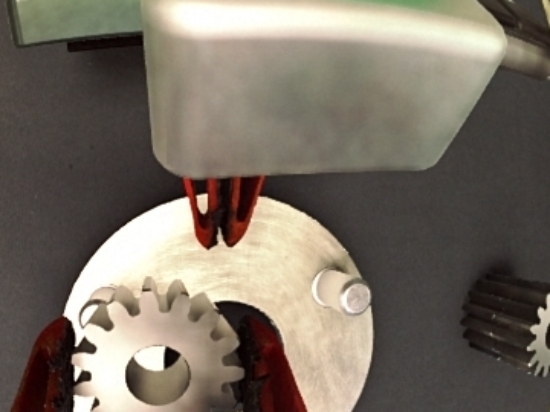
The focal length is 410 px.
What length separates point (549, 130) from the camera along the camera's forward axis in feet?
0.754

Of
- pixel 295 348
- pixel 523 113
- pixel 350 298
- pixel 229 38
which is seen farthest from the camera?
pixel 523 113

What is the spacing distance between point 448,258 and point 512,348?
5.6cm

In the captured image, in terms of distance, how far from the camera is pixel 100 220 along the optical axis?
0.154 metres

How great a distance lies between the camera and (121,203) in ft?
0.514

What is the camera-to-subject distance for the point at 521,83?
224mm

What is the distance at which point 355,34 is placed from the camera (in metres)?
0.035

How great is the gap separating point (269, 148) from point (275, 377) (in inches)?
2.84

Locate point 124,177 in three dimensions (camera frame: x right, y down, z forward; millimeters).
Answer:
(-60, -12, 158)

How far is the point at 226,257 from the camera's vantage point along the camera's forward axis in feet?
0.525

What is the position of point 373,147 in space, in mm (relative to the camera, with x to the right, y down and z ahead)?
(12, -7, 49)

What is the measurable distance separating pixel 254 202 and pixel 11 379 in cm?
13.1

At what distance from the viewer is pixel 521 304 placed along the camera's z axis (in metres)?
0.165

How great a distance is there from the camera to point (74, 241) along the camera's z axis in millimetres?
151

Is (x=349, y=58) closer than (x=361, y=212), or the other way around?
(x=349, y=58)

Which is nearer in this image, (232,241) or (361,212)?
(232,241)

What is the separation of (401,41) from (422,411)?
21.4 cm
